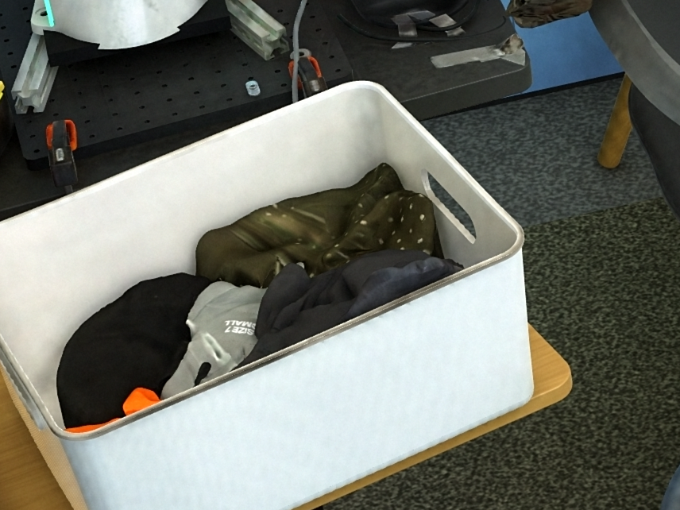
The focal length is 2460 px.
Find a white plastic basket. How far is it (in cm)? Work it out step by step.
Pixel: (28, 295)
Endpoints: (23, 420), (500, 205)
Apparent size = sqrt((500 - 23)^2 + (420 - 205)^2) = 523 px
Real size: about 40.0 cm
Distance from the camera = focal length * real size / apparent size = 2460 * 40.0 / 523 = 188.1 cm
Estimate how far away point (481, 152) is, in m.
3.423
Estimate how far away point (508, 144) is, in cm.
343.1
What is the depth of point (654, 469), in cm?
286.6
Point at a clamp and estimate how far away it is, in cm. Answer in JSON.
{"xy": [63, 175], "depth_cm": 211.4}
